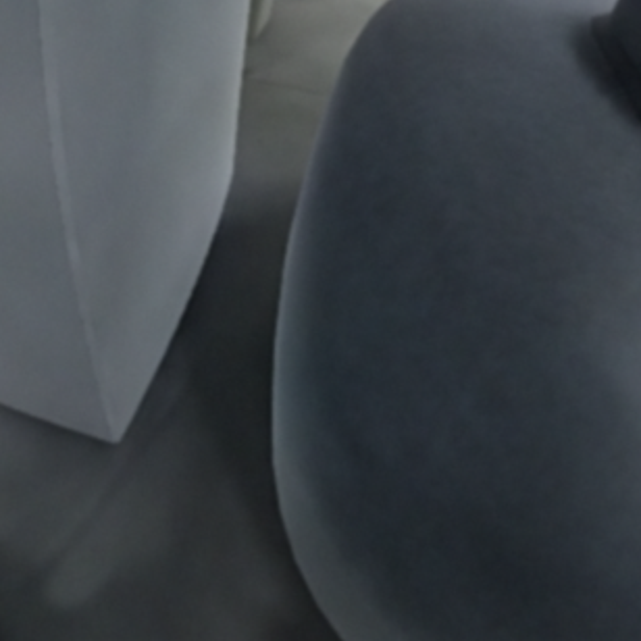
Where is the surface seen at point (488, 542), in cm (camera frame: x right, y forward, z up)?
(4.1, 14.2, -5.8)

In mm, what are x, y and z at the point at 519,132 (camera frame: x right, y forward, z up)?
(74, 205, 68)

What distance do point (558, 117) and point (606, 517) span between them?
0.156m

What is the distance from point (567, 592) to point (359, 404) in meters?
0.078

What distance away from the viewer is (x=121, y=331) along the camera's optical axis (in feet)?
1.047

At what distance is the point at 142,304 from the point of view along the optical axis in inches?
13.41

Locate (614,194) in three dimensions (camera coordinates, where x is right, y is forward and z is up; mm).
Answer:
(102, 186, 40)

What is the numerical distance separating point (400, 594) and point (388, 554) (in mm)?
15

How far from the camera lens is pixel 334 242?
0.654 ft

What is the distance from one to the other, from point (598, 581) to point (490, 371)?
6.2 cm

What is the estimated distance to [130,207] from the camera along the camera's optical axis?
0.276 meters

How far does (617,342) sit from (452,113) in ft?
0.359

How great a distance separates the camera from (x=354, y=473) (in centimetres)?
17.7

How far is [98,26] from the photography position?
0.185 metres

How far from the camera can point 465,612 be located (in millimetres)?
151

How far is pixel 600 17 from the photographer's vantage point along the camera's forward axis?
0.299m

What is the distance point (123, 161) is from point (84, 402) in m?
0.155

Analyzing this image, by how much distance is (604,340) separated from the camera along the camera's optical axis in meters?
0.149
